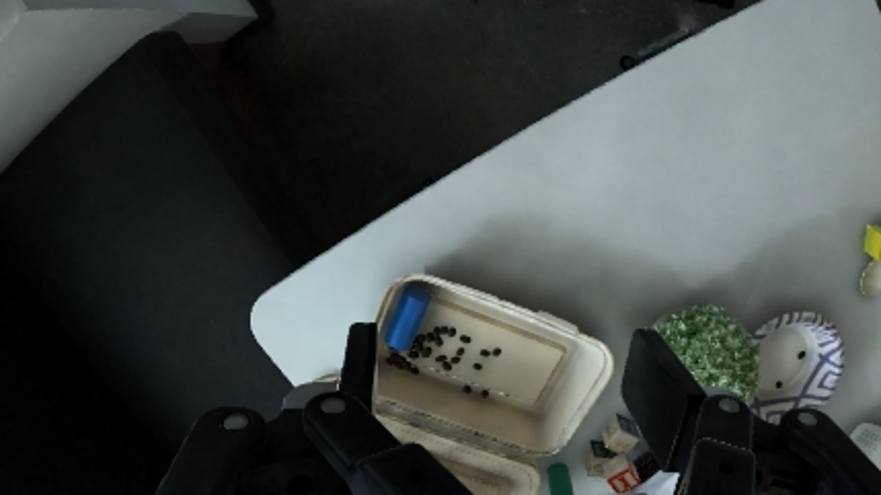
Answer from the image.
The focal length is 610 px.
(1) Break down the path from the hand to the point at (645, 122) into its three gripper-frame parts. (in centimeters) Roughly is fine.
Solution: 20 right, 3 up, 40 forward
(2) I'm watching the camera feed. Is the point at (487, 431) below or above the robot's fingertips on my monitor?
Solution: below
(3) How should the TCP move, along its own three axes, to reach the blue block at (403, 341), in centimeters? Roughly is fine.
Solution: 2 left, 20 down, 40 forward
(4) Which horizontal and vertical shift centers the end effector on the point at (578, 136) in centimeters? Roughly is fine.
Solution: 14 right, 1 up
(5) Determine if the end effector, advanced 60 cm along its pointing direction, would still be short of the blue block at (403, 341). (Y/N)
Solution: N
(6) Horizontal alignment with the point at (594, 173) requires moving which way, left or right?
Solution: right
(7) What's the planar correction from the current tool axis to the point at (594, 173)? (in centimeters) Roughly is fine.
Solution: 16 right, 3 down
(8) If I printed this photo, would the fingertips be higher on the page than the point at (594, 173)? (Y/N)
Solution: N
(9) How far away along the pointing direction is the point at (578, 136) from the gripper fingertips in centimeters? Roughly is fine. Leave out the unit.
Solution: 41
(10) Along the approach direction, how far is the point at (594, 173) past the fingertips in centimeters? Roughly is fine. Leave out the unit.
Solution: 41
